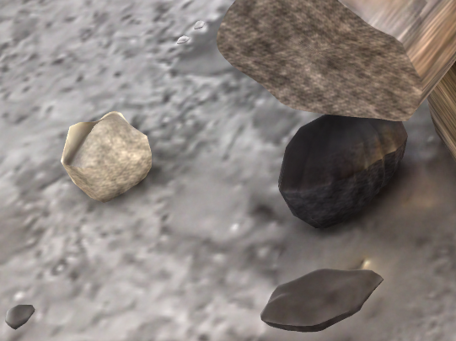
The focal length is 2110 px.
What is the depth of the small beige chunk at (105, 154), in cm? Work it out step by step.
Physical size ~ 3.9 cm
Endpoints: (70, 176), (141, 132)
Size in the image = sqrt((141 - 70)**2 + (176 - 132)**2) = 84 px
Distance from the camera = focal length * physical size / size in the image = 2110 * 3.9 / 84 = 98.0 cm
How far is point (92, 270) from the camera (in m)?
0.961
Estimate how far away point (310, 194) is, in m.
0.924
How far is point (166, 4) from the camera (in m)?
1.107
